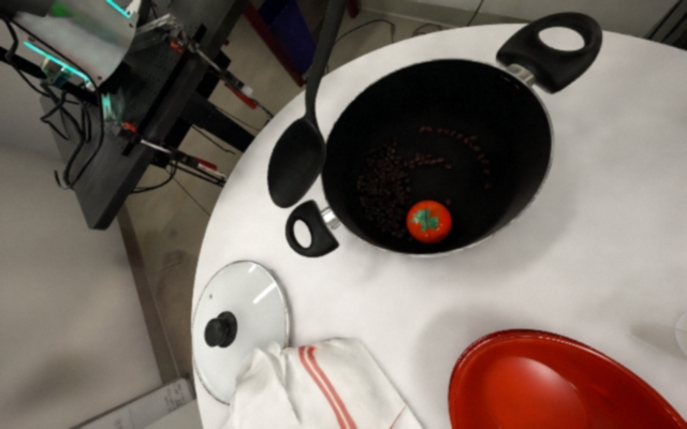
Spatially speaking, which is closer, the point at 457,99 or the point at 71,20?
the point at 457,99

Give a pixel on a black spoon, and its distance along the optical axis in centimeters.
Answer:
(287, 166), 24.7 centimeters

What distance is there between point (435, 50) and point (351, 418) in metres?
0.600

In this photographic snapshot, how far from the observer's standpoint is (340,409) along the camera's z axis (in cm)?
26.7

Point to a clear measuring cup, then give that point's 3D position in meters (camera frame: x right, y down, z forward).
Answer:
(656, 336), at (0.270, 0.105, 0.174)

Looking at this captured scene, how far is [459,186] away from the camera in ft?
0.989

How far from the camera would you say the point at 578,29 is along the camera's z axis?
0.636 feet

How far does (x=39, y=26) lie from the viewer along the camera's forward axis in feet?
1.082

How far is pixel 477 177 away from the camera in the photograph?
0.295 meters

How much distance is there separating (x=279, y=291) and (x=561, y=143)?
479 millimetres

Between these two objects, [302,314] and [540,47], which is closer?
[540,47]

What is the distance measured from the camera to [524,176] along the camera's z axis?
0.752 ft

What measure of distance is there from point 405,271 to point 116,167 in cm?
59.8

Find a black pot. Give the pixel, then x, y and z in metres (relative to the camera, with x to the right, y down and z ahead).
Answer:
[381,115], at (0.063, -0.164, 0.332)

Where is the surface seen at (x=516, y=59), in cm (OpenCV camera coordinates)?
(18.6, -16.7, 21.7)

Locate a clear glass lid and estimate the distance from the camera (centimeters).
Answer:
[230,326], 35.9 centimeters

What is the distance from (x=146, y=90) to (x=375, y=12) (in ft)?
5.735

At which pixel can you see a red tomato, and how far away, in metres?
[434, 216], 0.263 metres

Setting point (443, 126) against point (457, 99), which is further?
point (443, 126)

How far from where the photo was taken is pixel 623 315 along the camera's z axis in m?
0.213

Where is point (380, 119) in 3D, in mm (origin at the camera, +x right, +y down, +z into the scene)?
(62, -160, 339)

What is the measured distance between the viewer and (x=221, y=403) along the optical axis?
372 mm
